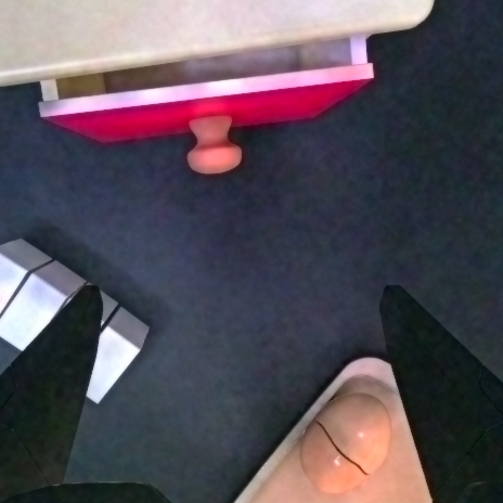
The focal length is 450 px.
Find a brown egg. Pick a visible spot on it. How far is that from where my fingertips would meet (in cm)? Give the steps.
Where the fingertips would meet: at (241, 296), depth ≈ 14.1 cm
Brown egg: at (363, 437), depth ≈ 24.0 cm
Forward = object depth − fingertip depth = 24.0 − 14.1 = 9.9 cm
Right of the fingertips ≈ 6.8 cm
Down from the fingertips ≈ 8.7 cm
Total distance = √(forward² + right² + down²) = √(9.9² + 6.8² + 8.7²) = 14.8 cm
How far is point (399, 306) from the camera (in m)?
0.13
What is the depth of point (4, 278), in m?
0.23
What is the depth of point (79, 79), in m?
0.19
